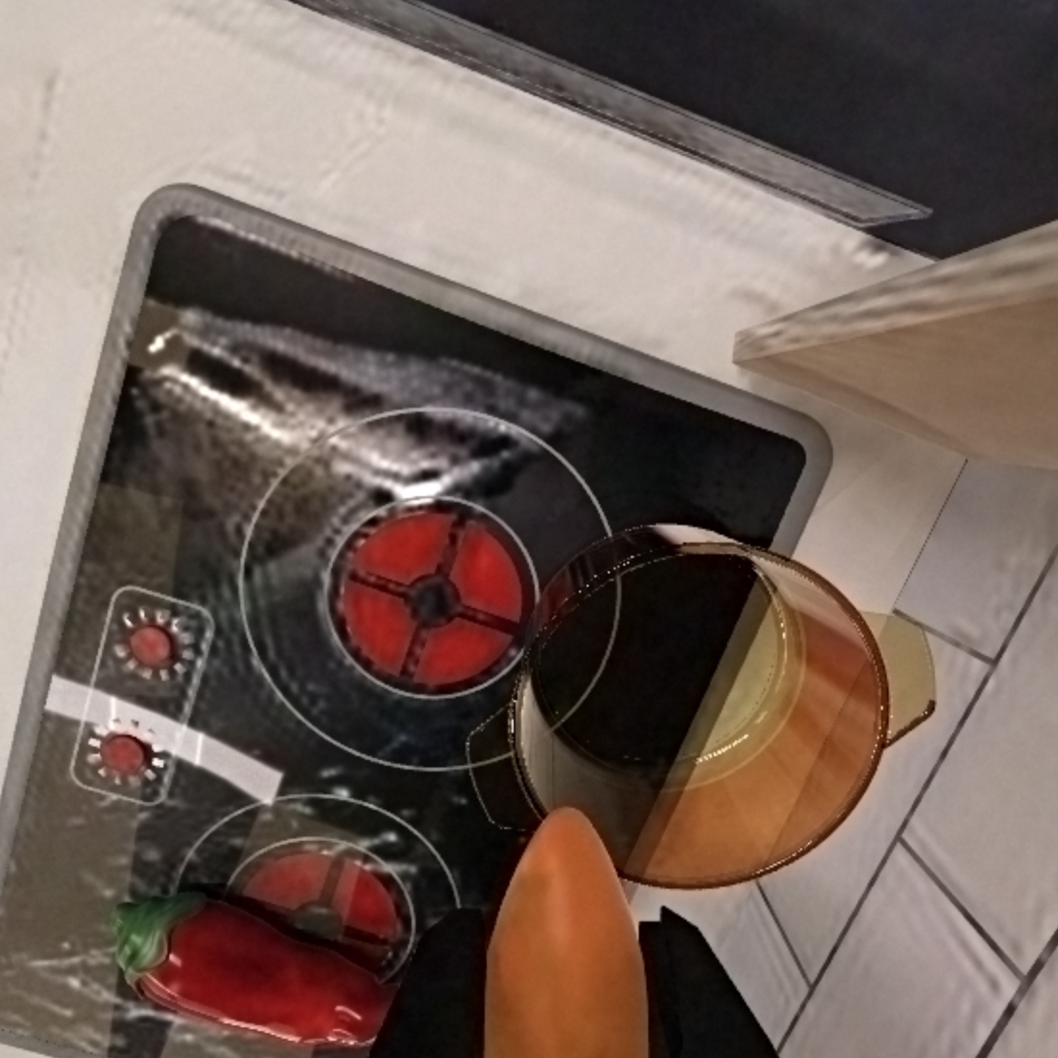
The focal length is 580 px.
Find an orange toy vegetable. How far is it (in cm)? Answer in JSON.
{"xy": [543, 1026], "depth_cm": 9.2}
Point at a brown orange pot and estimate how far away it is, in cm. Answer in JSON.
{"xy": [614, 718], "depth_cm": 16.9}
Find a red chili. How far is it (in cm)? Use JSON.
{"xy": [302, 995], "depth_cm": 16.6}
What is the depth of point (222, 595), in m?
0.16
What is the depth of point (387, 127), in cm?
14.5
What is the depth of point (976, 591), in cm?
14.5
